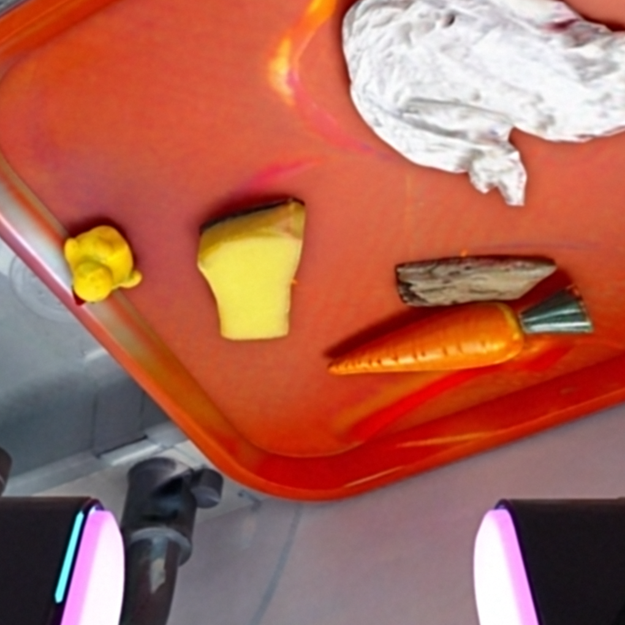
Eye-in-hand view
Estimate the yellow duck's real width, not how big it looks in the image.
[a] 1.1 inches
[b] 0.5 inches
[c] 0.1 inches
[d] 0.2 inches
[a]
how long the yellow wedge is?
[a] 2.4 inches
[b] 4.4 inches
[a]
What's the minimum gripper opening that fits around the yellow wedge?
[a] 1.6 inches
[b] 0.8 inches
[a]
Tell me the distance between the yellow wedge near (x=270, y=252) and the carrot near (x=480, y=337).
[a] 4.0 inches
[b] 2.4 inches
[a]
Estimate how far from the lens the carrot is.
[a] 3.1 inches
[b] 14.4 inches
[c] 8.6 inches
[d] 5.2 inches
[b]
